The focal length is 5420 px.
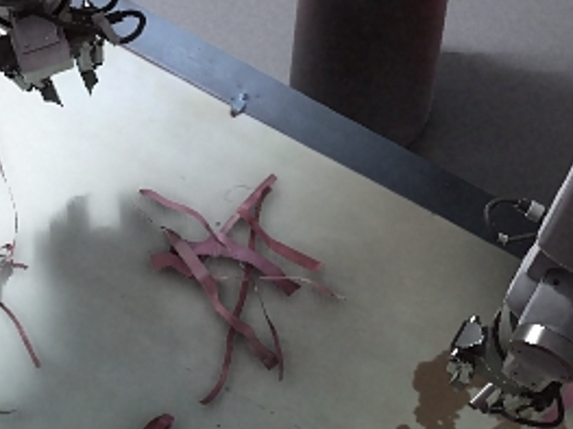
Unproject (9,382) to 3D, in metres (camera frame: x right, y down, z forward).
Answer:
(-0.230, 0.139, 4.497)

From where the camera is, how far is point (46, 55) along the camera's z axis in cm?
424.2

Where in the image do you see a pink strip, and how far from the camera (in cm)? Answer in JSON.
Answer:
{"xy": [179, 240], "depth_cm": 453.9}

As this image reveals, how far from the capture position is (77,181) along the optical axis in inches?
179.97

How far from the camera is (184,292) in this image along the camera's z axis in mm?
4535

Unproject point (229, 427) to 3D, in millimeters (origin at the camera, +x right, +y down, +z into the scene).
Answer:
(-47, 177, 4489)

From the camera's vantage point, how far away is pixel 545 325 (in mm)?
4067

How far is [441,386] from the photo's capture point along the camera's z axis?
177.62 inches

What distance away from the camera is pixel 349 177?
4583mm

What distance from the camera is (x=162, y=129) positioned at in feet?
15.071

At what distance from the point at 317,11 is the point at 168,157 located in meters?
0.188

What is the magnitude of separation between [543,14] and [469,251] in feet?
1.451

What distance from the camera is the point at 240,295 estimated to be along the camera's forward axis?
4.528 metres
